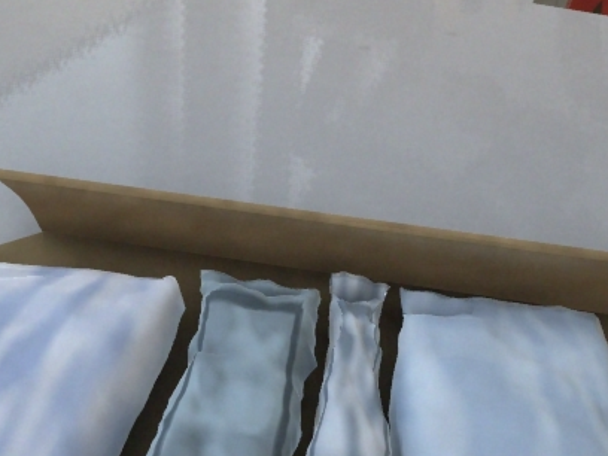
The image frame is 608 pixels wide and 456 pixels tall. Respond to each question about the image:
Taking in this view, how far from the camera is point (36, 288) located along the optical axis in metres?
0.165

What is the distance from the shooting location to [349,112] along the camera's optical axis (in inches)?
12.22

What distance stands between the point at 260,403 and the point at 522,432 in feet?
0.172

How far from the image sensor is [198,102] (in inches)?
12.01

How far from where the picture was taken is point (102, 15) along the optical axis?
381mm

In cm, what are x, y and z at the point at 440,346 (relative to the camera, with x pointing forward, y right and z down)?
(17.1, 3.2, 2.8)

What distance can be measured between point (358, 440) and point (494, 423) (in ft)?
0.095

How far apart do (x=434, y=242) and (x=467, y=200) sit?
0.073 metres

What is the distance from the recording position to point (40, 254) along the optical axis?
0.674 ft

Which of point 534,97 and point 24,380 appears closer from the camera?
point 24,380

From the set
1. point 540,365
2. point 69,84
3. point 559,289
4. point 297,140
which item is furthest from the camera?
point 69,84

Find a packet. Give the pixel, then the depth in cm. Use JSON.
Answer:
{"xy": [228, 398], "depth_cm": 14.7}

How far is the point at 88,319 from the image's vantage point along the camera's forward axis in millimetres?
157

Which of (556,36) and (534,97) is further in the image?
(556,36)

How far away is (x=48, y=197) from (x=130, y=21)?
0.671 feet

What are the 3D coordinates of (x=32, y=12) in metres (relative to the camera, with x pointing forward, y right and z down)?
(0.376, -0.145, -0.115)

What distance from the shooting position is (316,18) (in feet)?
1.335

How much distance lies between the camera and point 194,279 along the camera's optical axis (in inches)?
8.01
